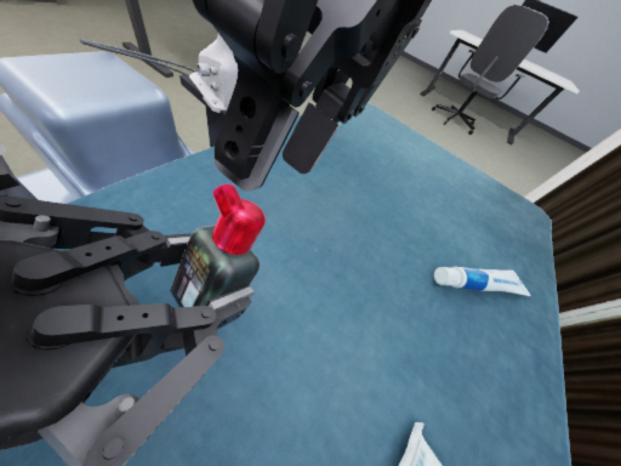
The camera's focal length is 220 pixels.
Report the depth value at point (175, 345). No need to be exact.
=> ~12 cm
Of point (28, 117) and point (38, 432), which sits deeper in the scene?
=> Point (28, 117)
What depth does the camera see point (11, 307) at? No need to be exact.
=> ~8 cm
